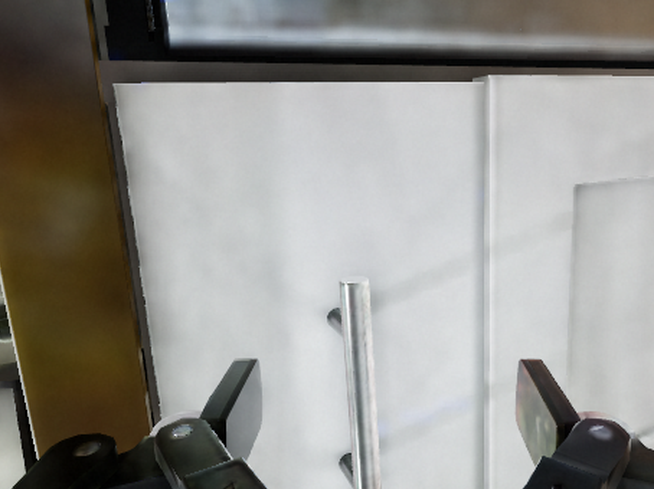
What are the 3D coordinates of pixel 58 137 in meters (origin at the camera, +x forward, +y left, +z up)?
(0.189, 0.091, 0.037)

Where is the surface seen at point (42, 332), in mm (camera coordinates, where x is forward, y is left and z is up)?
(199, 101, -32)

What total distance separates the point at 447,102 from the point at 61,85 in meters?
0.158

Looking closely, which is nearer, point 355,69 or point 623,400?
point 355,69

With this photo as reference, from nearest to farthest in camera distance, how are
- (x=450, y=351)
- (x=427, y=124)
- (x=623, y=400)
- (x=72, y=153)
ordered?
(x=72, y=153) → (x=427, y=124) → (x=450, y=351) → (x=623, y=400)

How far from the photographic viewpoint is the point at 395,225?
0.248m

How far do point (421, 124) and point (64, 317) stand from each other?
0.167m

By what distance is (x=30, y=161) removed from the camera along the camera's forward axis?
188mm

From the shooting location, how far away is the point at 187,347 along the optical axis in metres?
0.227

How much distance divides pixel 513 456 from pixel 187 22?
11.00 inches

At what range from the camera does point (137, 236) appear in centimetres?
21.3

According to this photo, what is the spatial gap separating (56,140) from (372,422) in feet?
0.526

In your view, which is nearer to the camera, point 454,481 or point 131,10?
point 131,10

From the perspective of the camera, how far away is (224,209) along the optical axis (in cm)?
22.2

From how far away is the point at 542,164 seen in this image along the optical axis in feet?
0.881

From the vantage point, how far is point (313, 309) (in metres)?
0.242

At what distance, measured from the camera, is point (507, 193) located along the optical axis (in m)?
0.264

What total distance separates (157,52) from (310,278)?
0.126 meters

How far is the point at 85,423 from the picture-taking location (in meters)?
0.209

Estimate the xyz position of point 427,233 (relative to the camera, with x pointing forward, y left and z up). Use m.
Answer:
(0.254, -0.050, 0.005)

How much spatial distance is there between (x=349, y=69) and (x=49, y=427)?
19.3 centimetres

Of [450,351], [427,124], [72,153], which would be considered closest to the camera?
[72,153]

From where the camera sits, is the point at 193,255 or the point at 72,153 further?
the point at 193,255
